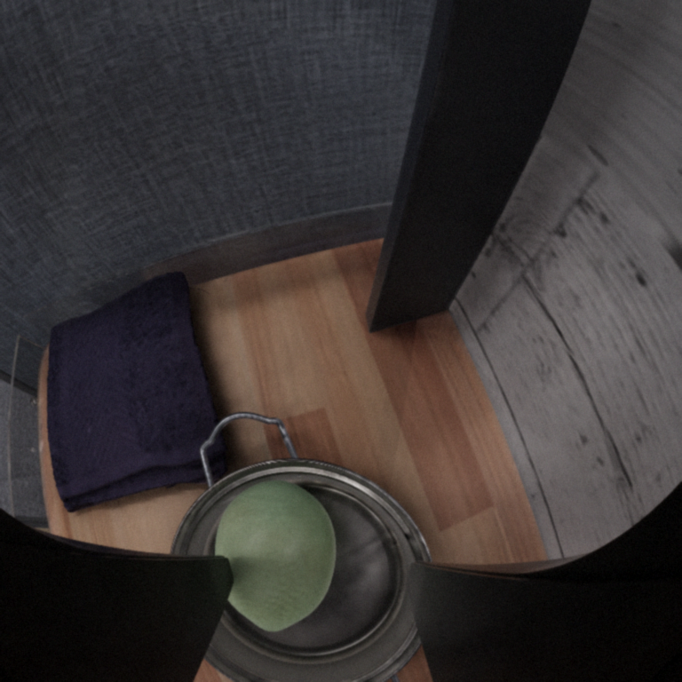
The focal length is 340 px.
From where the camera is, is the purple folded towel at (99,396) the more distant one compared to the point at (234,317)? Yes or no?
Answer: no
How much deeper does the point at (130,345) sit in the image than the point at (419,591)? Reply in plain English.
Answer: Approximately 77mm.
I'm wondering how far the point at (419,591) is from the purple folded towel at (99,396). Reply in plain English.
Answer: They're about 159mm apart.
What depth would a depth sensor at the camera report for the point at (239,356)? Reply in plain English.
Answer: About 164mm.
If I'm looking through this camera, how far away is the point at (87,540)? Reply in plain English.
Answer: Its depth is about 116mm.
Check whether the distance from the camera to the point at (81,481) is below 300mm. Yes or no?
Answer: yes
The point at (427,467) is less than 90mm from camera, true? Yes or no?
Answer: no
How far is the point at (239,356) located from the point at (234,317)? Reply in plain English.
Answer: Just about 23mm.
